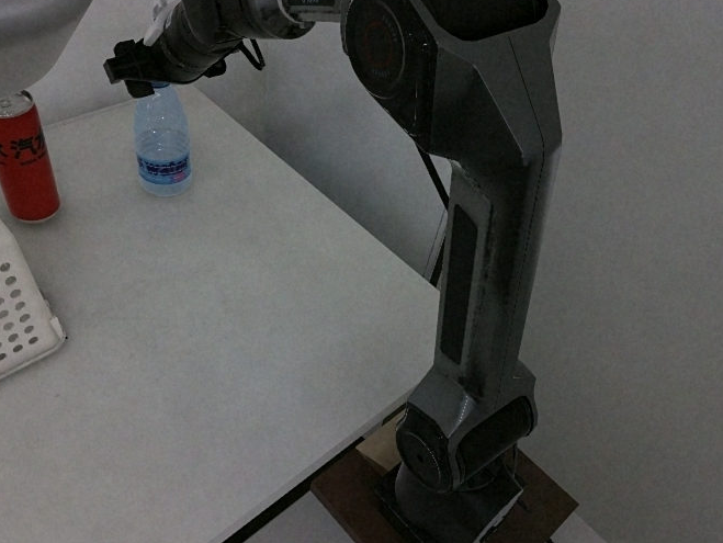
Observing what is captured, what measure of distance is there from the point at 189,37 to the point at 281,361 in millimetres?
320

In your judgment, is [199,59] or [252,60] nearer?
[199,59]

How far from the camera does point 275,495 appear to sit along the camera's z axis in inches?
22.61

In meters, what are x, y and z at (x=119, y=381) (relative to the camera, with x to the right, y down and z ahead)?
(-0.236, 0.107, 0.618)

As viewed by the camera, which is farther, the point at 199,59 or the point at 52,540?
the point at 199,59

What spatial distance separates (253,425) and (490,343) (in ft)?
0.975

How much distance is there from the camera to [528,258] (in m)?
0.369

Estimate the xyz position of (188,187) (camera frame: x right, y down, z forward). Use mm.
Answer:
(-224, -109, 828)

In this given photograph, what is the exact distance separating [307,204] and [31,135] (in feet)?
1.078

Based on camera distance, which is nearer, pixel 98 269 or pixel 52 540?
pixel 52 540

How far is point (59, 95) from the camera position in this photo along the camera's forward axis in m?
0.854

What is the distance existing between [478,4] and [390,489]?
407 mm

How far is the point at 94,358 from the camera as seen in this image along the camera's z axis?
2.073 feet

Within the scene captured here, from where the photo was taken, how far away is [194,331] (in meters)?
0.672

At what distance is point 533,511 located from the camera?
0.613 m

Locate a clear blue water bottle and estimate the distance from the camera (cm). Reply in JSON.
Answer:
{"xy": [162, 156], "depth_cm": 75.6}

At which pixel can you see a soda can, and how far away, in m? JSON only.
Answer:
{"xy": [35, 184], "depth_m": 0.704}

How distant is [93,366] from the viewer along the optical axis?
0.625 meters

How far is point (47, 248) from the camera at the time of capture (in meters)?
0.721
